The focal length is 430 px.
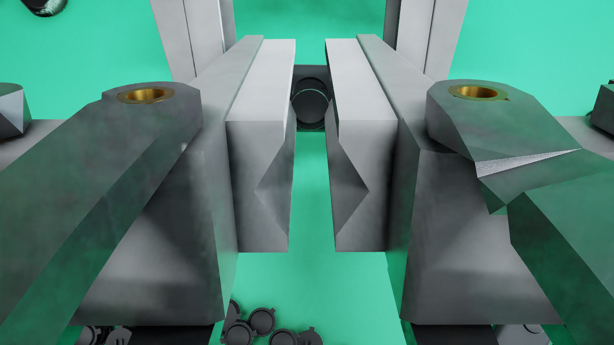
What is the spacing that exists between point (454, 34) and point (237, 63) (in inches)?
2.15

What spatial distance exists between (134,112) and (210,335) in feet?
0.10

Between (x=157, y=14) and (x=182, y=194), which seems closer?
(x=182, y=194)

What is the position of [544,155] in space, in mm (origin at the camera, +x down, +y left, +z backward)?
(-1, -19, -35)

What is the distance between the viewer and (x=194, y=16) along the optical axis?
10.1 cm

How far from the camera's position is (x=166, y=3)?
9.9cm

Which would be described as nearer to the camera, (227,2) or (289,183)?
(289,183)

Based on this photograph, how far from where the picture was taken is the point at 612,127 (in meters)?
0.04

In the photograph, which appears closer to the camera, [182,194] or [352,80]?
[182,194]

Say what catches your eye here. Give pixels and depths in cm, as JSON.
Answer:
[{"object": "small black button", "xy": [318, 101], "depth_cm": 11.0}]

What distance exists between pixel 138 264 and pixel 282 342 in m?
0.14

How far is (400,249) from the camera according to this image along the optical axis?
54mm

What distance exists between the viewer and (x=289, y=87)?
7.3 cm

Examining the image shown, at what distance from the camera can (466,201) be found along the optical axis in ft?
0.15

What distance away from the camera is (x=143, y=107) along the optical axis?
4.2 centimetres

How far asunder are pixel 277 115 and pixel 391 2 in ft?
0.24

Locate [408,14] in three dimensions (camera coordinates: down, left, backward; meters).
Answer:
(-0.037, -0.024, -0.101)

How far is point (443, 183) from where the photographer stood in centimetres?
4.5
